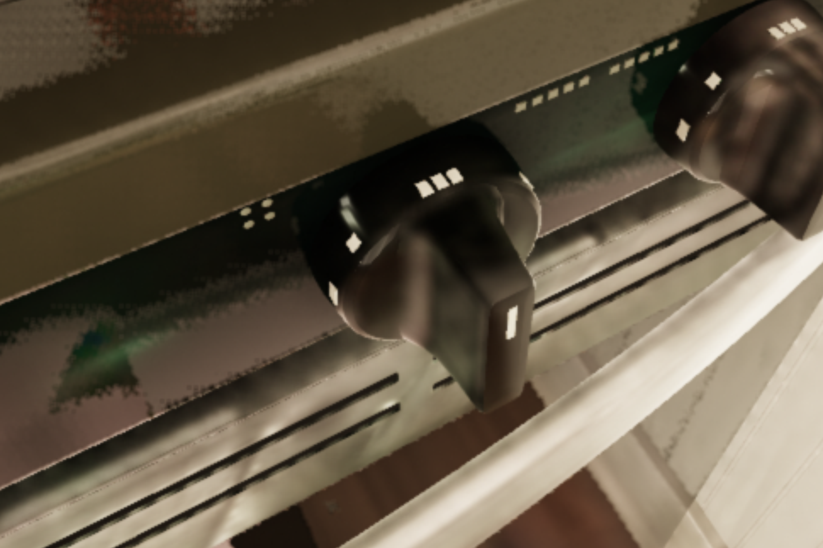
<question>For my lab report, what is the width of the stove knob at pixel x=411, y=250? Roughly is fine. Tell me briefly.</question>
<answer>Around 5 cm, I'd say.</answer>
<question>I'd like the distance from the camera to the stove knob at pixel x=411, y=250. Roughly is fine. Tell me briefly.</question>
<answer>20 cm, roughly.</answer>
